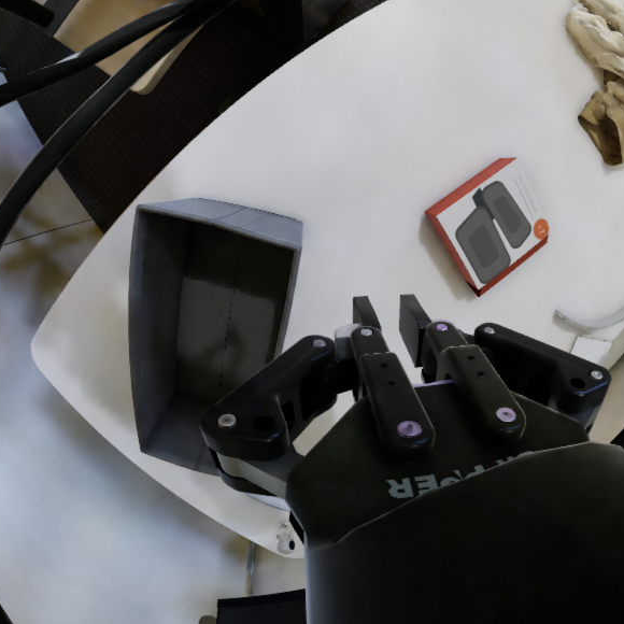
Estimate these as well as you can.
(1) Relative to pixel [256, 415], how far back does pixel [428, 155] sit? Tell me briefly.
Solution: Around 10 inches, I think.
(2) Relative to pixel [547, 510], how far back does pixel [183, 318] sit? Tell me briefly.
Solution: Around 15 inches, I think.
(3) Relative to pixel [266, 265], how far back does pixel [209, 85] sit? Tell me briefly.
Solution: Around 22 inches, I think.
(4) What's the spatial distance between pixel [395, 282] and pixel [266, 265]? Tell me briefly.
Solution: About 6 inches.
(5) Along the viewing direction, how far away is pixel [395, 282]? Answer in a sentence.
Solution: The depth is 16 inches.
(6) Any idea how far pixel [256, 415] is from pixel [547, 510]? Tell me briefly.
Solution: Roughly 3 inches.
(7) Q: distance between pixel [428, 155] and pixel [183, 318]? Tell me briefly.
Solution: Around 14 inches, point to point.
